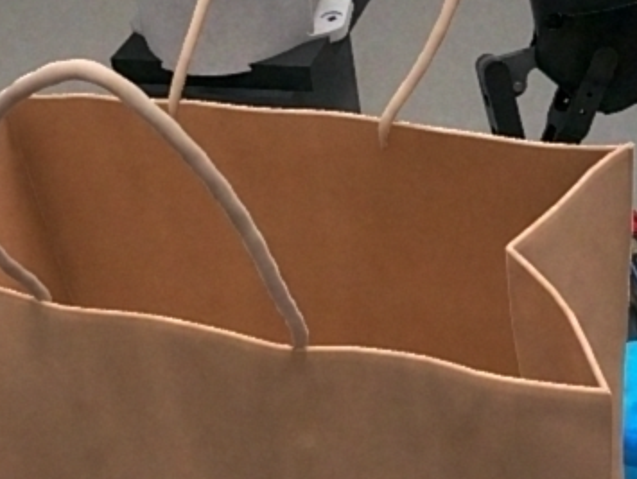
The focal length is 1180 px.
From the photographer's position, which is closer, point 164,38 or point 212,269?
point 212,269

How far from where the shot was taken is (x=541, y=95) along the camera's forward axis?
217.0 centimetres

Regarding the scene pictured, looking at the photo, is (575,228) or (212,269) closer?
(575,228)

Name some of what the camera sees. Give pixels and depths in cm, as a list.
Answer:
- brown paper bag (343,449): 30.2 cm

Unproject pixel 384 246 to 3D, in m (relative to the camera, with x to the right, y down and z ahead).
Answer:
(0.022, 0.002, 0.392)

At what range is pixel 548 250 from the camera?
1.052 feet

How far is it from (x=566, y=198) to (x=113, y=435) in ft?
0.456

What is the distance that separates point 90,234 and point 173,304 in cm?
4.2

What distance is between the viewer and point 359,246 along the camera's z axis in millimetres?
397

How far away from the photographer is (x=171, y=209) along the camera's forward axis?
1.351 ft

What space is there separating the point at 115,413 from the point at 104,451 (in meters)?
0.017

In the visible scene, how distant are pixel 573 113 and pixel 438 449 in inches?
12.69

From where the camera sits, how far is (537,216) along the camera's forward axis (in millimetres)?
360

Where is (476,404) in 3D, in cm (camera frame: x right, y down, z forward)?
(3.5, 3.7, 27.5)

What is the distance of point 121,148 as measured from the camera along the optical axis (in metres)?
0.400

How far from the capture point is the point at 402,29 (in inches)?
96.18

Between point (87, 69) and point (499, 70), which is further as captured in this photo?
point (499, 70)

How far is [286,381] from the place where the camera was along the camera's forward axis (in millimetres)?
290
